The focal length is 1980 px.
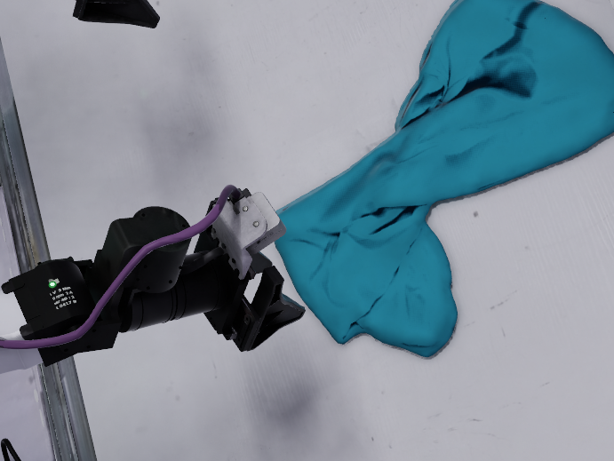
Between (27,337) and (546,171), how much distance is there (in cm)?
63.9

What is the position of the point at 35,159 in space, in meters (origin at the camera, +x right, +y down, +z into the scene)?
(-0.327, -0.086, 2.388)

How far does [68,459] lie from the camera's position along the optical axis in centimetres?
219.9

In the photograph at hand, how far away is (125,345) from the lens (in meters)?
2.222

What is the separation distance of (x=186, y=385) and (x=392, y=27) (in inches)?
18.77

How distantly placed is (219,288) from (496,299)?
1.162 ft

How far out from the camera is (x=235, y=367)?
7.078 ft

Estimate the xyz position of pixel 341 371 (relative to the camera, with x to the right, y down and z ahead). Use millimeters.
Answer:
(37, 150, 2107)

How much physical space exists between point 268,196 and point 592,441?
49.3 cm

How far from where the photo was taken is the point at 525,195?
6.952ft

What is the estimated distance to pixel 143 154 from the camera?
2331 millimetres

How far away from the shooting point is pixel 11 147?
242.6 cm

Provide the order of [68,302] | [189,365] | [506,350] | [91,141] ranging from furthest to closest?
[91,141]
[189,365]
[506,350]
[68,302]

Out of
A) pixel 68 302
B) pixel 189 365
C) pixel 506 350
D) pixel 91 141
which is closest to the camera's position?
pixel 68 302

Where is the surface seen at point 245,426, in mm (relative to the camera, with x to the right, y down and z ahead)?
(-66, 210, 2120)

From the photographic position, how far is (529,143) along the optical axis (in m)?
2.139

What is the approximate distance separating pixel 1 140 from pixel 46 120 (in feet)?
0.231

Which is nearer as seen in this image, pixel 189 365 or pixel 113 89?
pixel 189 365

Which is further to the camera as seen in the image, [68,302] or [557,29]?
[557,29]

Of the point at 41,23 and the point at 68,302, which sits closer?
the point at 68,302

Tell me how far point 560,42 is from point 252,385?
506 mm

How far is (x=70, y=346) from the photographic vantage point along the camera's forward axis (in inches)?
70.49

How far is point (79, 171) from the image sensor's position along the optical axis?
2.355 meters
